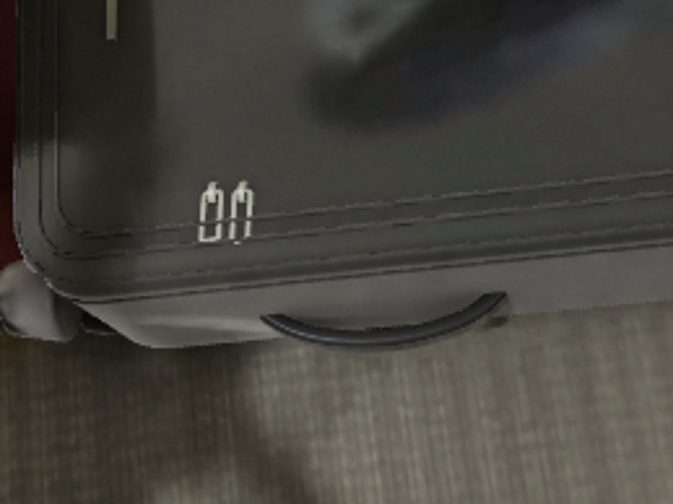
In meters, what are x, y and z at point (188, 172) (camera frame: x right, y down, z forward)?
(-0.096, -0.052, 0.834)

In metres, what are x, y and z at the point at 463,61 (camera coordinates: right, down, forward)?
(0.082, -0.124, 0.826)

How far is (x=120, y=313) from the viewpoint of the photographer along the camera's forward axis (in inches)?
34.99

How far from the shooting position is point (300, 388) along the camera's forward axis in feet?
3.315

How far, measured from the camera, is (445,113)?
0.819 meters

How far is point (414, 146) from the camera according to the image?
2.677ft

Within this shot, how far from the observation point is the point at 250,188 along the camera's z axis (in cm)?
82.5

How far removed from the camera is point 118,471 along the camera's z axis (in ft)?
3.330

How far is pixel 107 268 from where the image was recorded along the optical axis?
32.56 inches

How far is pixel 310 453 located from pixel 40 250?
281mm

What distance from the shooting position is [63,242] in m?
0.834
